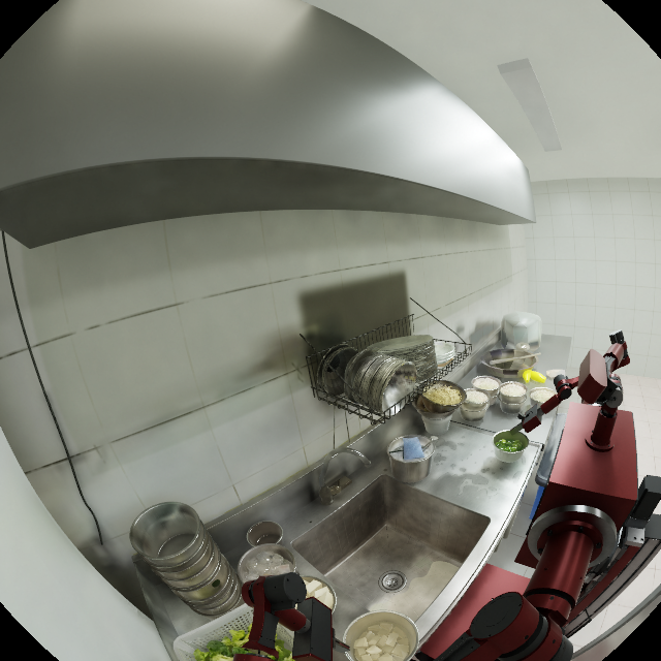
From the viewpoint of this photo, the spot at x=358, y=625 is 464 millimetres away.
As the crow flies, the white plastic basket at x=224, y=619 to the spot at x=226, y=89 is 1156 millimetres.
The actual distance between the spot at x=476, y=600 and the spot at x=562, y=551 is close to 1005 millimetres.
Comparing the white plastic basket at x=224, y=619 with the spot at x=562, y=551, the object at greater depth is the white plastic basket at x=224, y=619.
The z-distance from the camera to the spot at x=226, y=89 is 351 millimetres.
